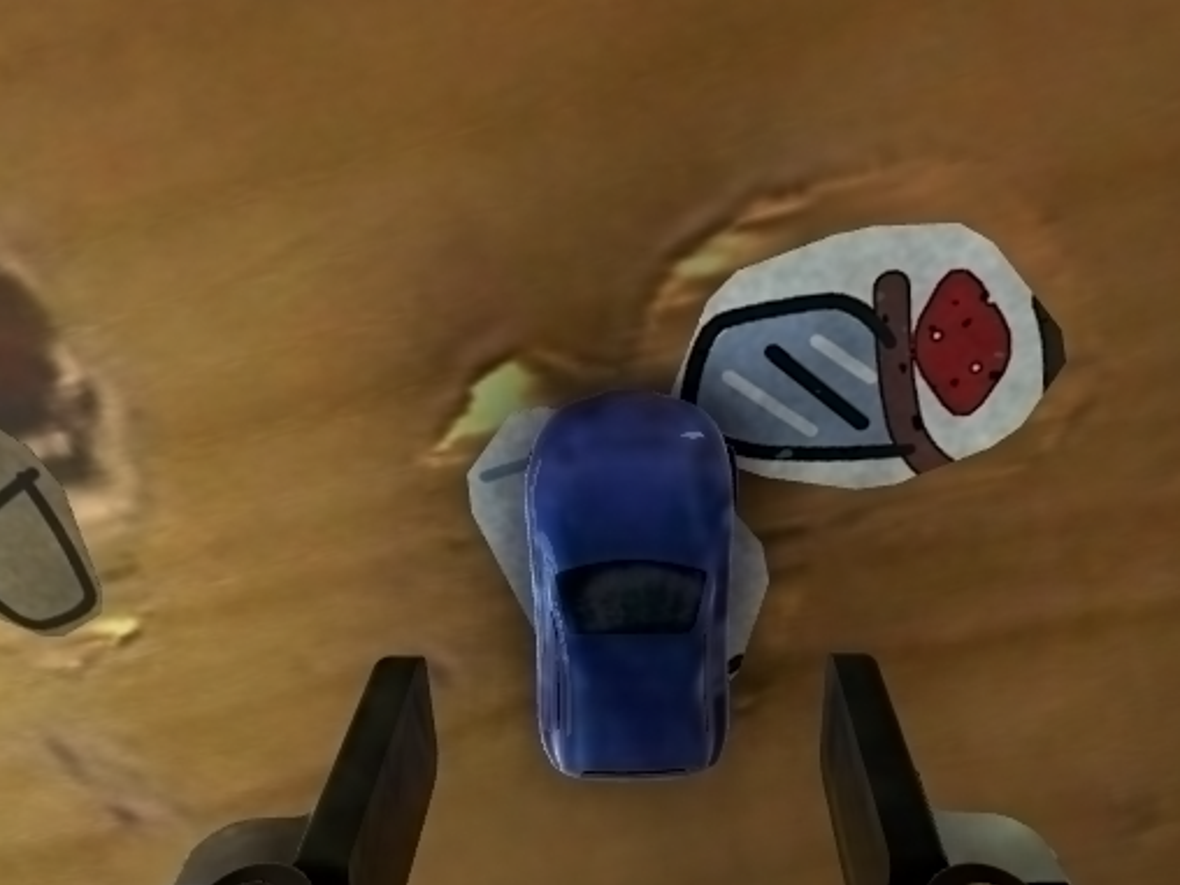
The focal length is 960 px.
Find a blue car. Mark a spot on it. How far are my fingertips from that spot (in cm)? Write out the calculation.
Where the fingertips would meet: pixel (627, 690), depth ≈ 14.1 cm
Blue car: pixel (612, 584), depth ≈ 14.5 cm
Forward = object depth − fingertip depth = 14.5 − 14.1 = 0.4 cm
Right of the fingertips ≈ -0.2 cm
Down from the fingertips ≈ -1.5 cm
Distance = √(forward² + right² + down²) = √(0.4² + (-0.2)² + (-1.5)²) = 1.6 cm
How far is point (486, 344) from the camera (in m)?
0.147
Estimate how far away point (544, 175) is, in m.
0.136
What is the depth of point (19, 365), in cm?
14.8
